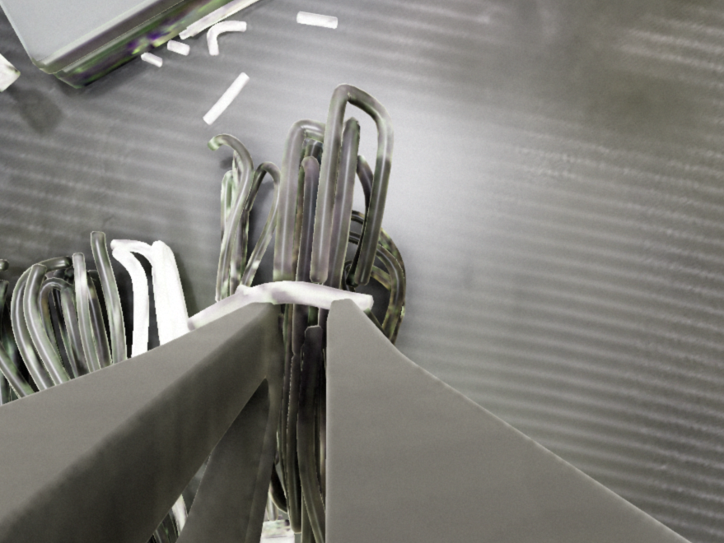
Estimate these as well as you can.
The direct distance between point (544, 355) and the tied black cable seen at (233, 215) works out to 112 mm.
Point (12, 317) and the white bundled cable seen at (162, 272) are 38 mm apart.
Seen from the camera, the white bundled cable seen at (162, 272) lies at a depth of 129 mm.
